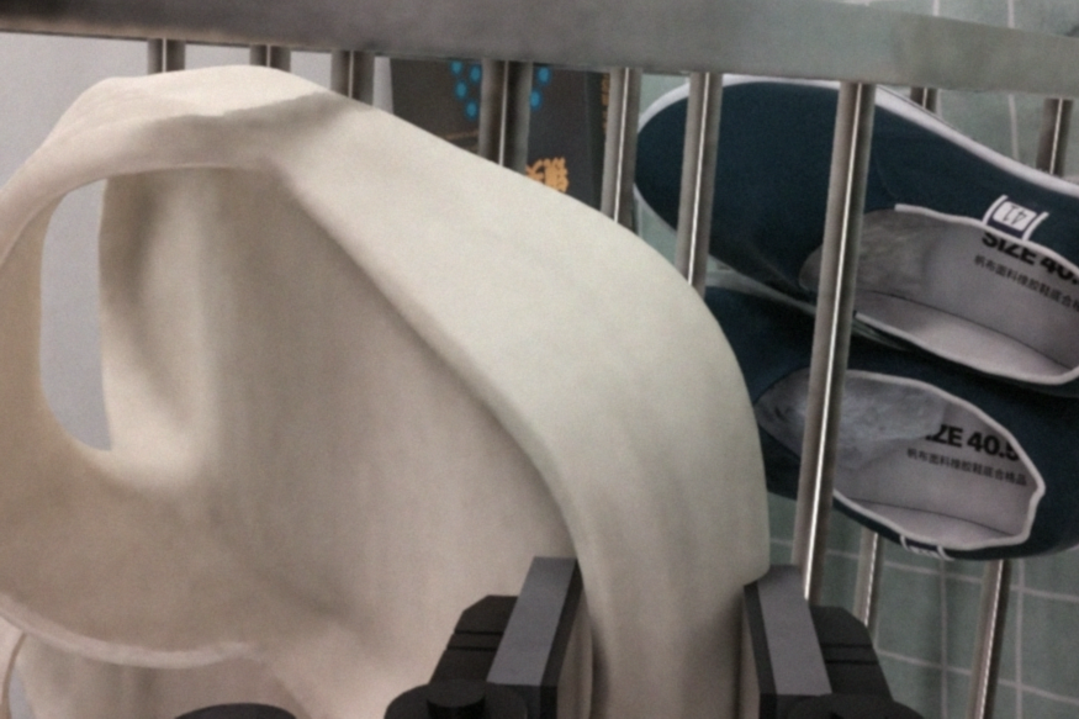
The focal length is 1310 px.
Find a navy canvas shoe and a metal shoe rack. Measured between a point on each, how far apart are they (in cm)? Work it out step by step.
Navy canvas shoe: pixel (932, 239), depth ~ 52.0 cm
Metal shoe rack: pixel (255, 8), depth ~ 22.2 cm
Difference in the image plane ~ 18.5 cm
Depth difference = 52.0 - 22.2 = 29.8 cm
Straight-line distance = sqrt(difference in the image plane**2 + depth difference**2) = sqrt(18.5**2 + 29.8**2) = 35.1 cm
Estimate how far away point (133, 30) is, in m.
0.21
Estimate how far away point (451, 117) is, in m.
0.81
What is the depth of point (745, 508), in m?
0.14
